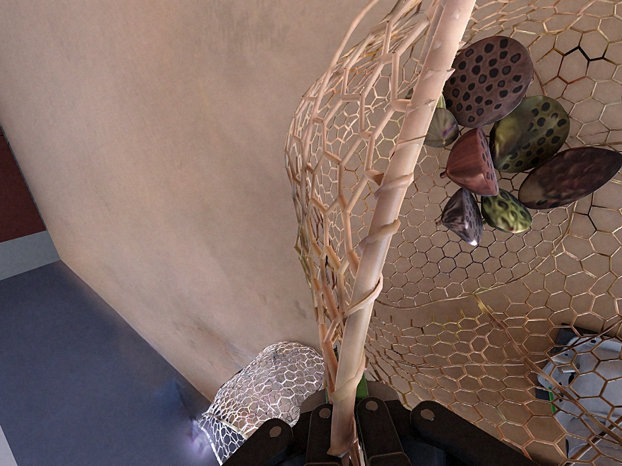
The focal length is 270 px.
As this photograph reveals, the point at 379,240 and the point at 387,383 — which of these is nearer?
the point at 379,240

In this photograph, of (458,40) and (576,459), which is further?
(576,459)

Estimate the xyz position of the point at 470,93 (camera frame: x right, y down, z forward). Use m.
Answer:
(0.237, -0.208, 0.401)

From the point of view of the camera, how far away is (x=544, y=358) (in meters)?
0.388

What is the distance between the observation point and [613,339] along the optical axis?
0.507 meters

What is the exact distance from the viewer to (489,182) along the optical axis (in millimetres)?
392

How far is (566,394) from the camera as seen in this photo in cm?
34.1

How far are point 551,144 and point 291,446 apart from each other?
56.1 centimetres

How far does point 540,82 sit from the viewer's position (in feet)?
1.402

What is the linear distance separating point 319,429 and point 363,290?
0.060m

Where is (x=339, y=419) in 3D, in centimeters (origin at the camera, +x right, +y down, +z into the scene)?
(0.9, 5.7, 8.3)

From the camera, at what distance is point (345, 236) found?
0.105 metres

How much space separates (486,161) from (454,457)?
0.408 metres

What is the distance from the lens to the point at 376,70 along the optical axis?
0.371ft

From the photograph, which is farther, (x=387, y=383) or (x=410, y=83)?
(x=410, y=83)

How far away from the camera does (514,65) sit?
36.1cm

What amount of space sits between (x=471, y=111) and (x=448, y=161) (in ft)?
0.251
